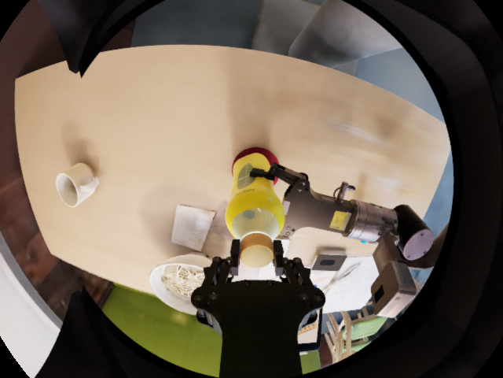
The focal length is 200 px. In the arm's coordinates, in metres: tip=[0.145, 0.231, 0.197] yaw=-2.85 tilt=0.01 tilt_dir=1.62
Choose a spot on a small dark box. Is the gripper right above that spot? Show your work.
Small dark box: at (321, 258)
Going straight down, the gripper lands at: (254, 178)
Error right in the image ≈ 0.174 m
Error up in the image ≈ -0.215 m
Image right, in the arm's axes = (cos(yaw), sin(yaw)) = (cos(-2.85), sin(-2.85)) = (-0.958, -0.287)
Image up, in the arm's axes = (-sin(yaw), cos(yaw)) = (0.287, -0.958)
Move = error right · image right + error up · image up = 0.174 · (-0.958, -0.287) + (-0.215) · (0.287, -0.958) = (-0.228, 0.156) m
New position = tip + move = (0.145, 0.231) + (-0.228, 0.156) = (-0.083, 0.387) m
Length of the move = √((-0.228)² + 0.156²) = 0.276 m
Lined up (within 0.02 m)? 0.276 ≥ 0.02, so no
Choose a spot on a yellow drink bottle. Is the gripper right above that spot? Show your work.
Yellow drink bottle: at (262, 207)
Going straight down, the gripper lands at: (254, 178)
Error right in the image ≈ 0.006 m
Error up in the image ≈ 0.026 m (measured parallel to the ground, though from here the point appears below the landing spot)
Image right, in the arm's axes = (cos(yaw), sin(yaw)) = (cos(-2.85), sin(-2.85)) = (-0.958, -0.287)
Image up, in the arm's axes = (-sin(yaw), cos(yaw)) = (0.287, -0.958)
Move = error right · image right + error up · image up = 0.006 · (-0.958, -0.287) + 0.026 · (0.287, -0.958) = (0.002, -0.027) m
New position = tip + move = (0.145, 0.231) + (0.002, -0.027) = (0.147, 0.204) m
Length of the move = √(0.002² + (-0.027)²) = 0.027 m
Lined up (within 0.02 m)? 0.027 ≥ 0.02, so no
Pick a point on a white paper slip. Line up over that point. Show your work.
White paper slip: at (184, 231)
Going straight down, the gripper lands at: (254, 178)
Error right in the image ≈ -0.158 m
Error up in the image ≈ -0.151 m
Image right, in the arm's axes = (cos(yaw), sin(yaw)) = (cos(-2.85), sin(-2.85)) = (-0.958, -0.287)
Image up, in the arm's axes = (-sin(yaw), cos(yaw)) = (0.287, -0.958)
Move = error right · image right + error up · image up = -0.158 · (-0.958, -0.287) + (-0.151) · (0.287, -0.958) = (0.108, 0.190) m
New position = tip + move = (0.145, 0.231) + (0.108, 0.190) = (0.253, 0.421) m
Length of the move = √(0.108² + 0.190²) = 0.219 m
Lined up already (within 0.02 m)? 0.219 ≥ 0.02, so no
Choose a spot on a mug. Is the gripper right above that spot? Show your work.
Mug: at (82, 178)
Going straight down, the gripper lands at: (254, 178)
Error right in the image ≈ -0.378 m
Error up in the image ≈ 0.000 m
Image right, in the arm's axes = (cos(yaw), sin(yaw)) = (cos(-2.85), sin(-2.85)) = (-0.958, -0.287)
Image up, in the arm's axes = (-sin(yaw), cos(yaw)) = (0.287, -0.958)
Move = error right · image right + error up · image up = -0.378 · (-0.958, -0.287) + 0.000 · (0.287, -0.958) = (0.362, 0.108) m
New position = tip + move = (0.145, 0.231) + (0.362, 0.108) = (0.507, 0.339) m
Length of the move = √(0.362² + 0.108²) = 0.378 m
Lined up (within 0.02 m)? 0.378 ≥ 0.02, so no
